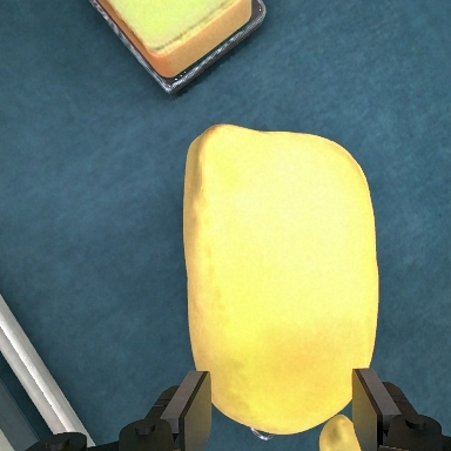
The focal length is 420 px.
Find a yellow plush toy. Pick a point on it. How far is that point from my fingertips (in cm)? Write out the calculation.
Where the fingertips would meet: pixel (281, 401), depth ≈ 14.4 cm
Yellow plush toy: pixel (283, 376), depth ≈ 18.9 cm
Forward = object depth - fingertip depth = 18.9 - 14.4 = 4.5 cm
Right of the fingertips ≈ 0.1 cm
Down from the fingertips ≈ 0.7 cm
Total distance = √(forward² + right² + down²) = √(4.5² + 0.1² + 0.7²) = 4.6 cm
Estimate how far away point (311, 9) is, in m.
0.284
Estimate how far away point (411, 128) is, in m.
0.294
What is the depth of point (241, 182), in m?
0.188
